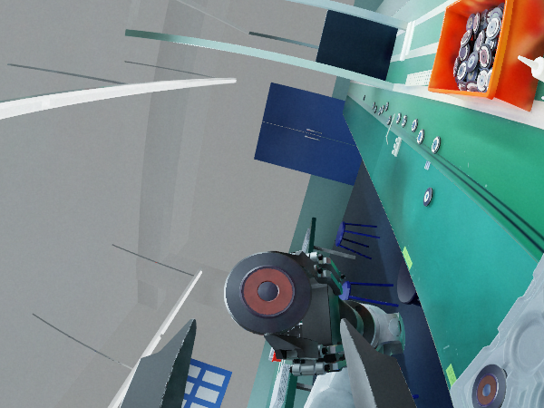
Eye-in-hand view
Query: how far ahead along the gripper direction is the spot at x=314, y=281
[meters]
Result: around 0.124 meters
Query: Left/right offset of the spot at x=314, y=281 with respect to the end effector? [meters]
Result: 0.039 meters right
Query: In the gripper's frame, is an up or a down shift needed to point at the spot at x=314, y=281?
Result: down
